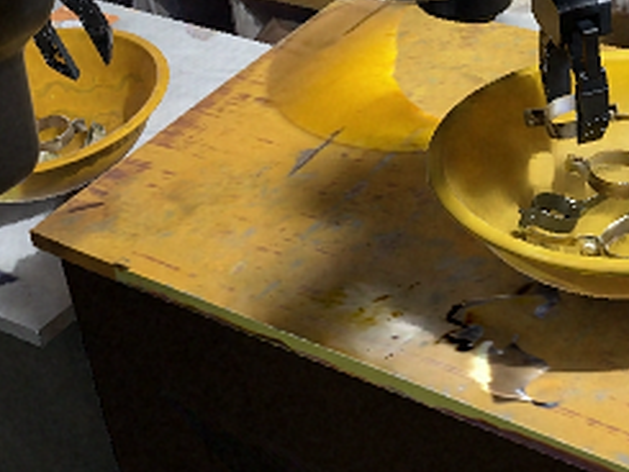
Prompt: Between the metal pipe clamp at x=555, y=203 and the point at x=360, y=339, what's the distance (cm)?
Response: 27 cm.

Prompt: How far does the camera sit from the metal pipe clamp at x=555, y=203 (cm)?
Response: 165 cm.

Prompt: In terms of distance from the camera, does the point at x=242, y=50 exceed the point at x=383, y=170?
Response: Yes.

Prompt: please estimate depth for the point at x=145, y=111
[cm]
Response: 198 cm.

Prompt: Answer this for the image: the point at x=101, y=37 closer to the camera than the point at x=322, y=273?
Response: No.

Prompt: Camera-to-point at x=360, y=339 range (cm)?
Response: 155 cm.

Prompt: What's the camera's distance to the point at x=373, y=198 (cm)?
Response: 175 cm.

